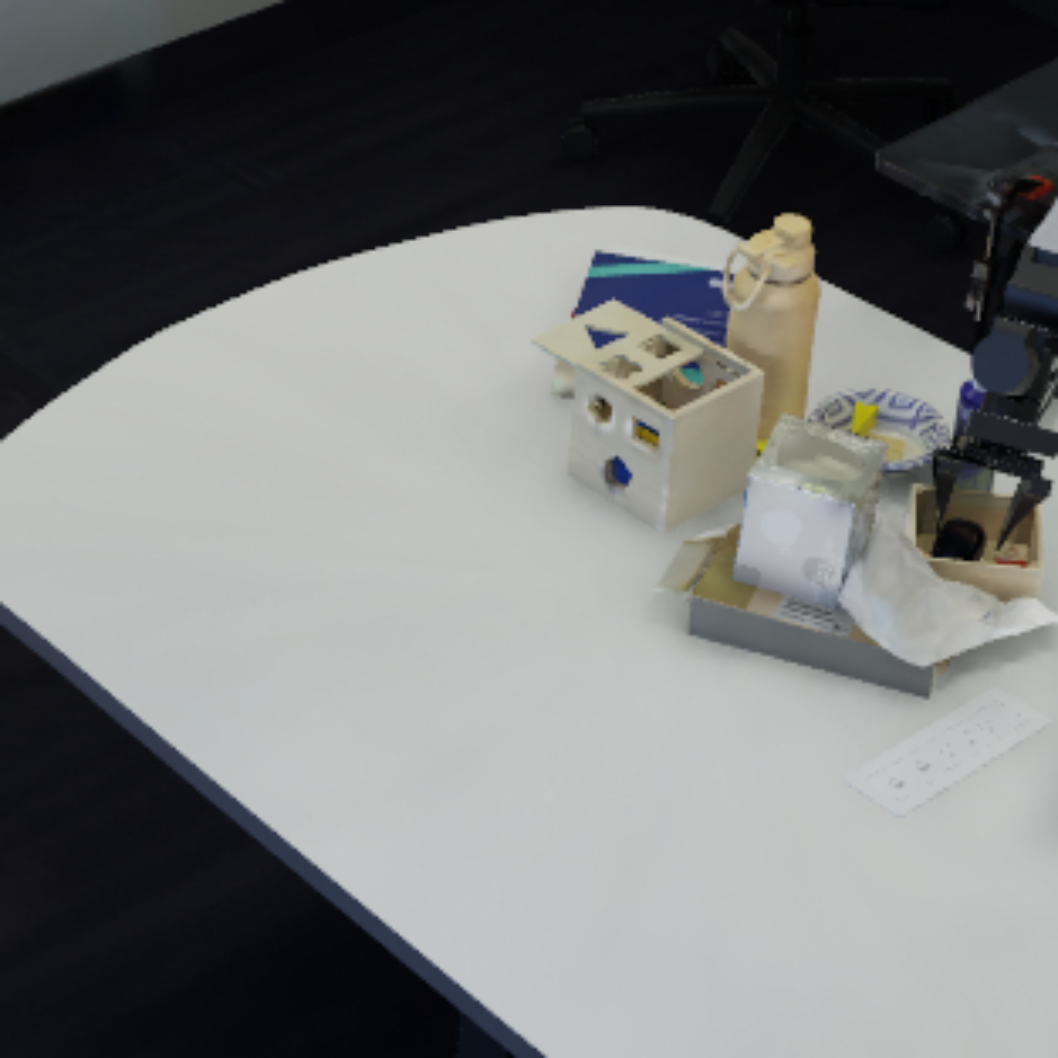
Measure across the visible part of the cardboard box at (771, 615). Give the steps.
Real span ≈ 25.9 cm
Opposite edges: (676, 556), (890, 689)
Span in the image = √((890 - 676)² + (689 - 556)²) = 252 px
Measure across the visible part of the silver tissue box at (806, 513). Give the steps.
Real span ≈ 17.0 cm
Opposite edges: (783, 594), (832, 425)
Span in the image = √((832 - 783)² + (594 - 425)²) = 176 px
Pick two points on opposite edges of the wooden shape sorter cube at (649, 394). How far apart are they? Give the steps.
Real span ≈ 19.4 cm
Opposite edges: (595, 490), (687, 328)
Span in the image = √((687 - 595)² + (490 - 328)²) = 186 px
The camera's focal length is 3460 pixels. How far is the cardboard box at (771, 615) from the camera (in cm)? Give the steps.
Depth = focal length · real span / span in the image = 3460 · 25.9 / 252 = 355.6 cm
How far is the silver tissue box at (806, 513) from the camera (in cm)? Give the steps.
Depth = focal length · real span / span in the image = 3460 · 17.0 / 176 = 334.2 cm
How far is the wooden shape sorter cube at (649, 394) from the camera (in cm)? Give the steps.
Depth = focal length · real span / span in the image = 3460 · 19.4 / 186 = 360.9 cm
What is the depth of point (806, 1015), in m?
2.989
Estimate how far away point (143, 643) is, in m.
3.352
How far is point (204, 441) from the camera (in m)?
3.634
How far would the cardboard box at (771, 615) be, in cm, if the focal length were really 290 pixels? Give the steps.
Depth = focal length · real span / span in the image = 290 · 25.9 / 252 = 29.8 cm
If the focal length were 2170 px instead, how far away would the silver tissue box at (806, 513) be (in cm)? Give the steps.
Depth = focal length · real span / span in the image = 2170 · 17.0 / 176 = 209.6 cm
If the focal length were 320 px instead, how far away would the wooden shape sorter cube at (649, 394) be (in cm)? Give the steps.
Depth = focal length · real span / span in the image = 320 · 19.4 / 186 = 33.4 cm
